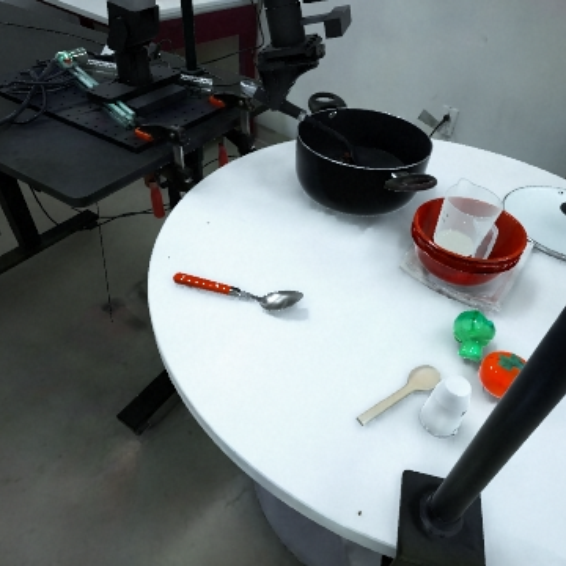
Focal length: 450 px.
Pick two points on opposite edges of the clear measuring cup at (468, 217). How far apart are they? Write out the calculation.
True size ≈ 7.8 cm
Edge pixels: (440, 210), (495, 225)
Size in the image = √((495 − 440)² + (225 − 210)²) = 57 px
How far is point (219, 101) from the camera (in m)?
0.93
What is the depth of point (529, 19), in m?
1.52
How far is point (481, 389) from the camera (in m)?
0.55
